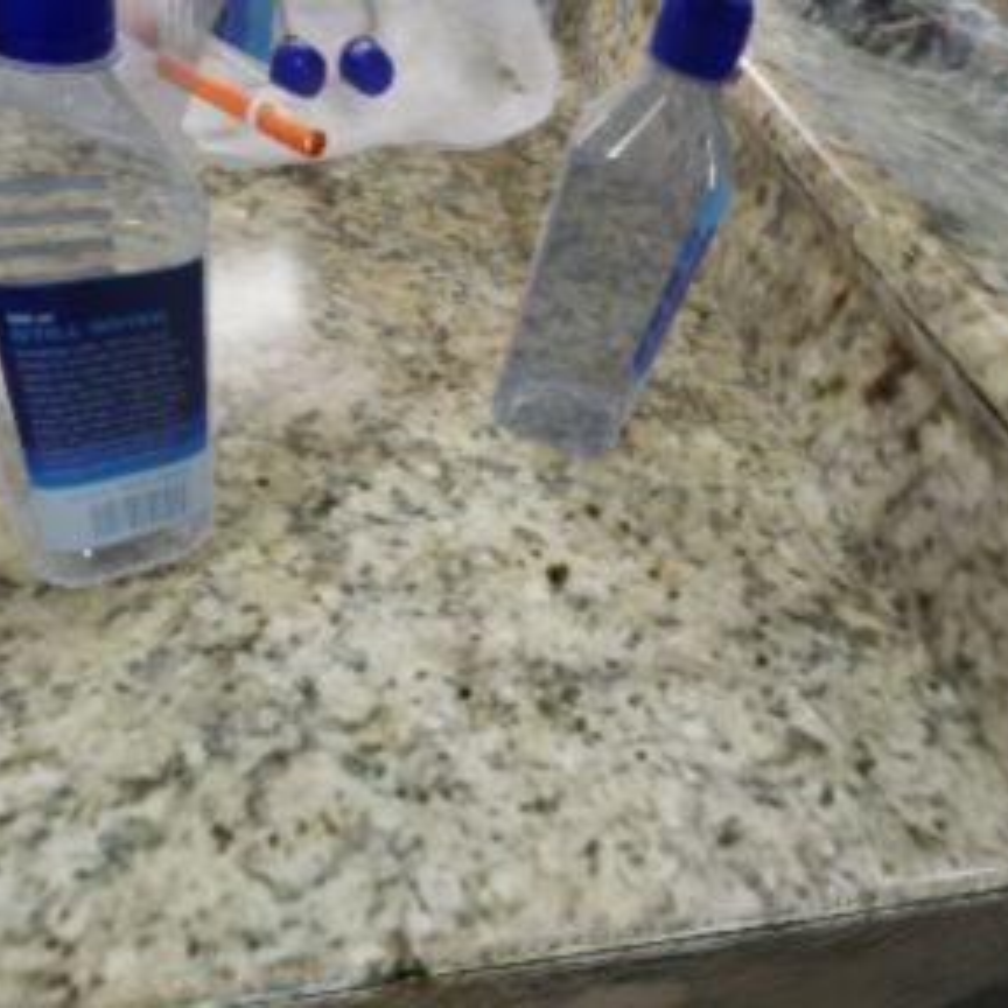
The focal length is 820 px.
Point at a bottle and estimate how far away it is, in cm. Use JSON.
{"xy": [656, 208], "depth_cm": 28.2}
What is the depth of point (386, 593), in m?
0.296
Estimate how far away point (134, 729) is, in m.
0.241
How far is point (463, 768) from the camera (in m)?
0.257
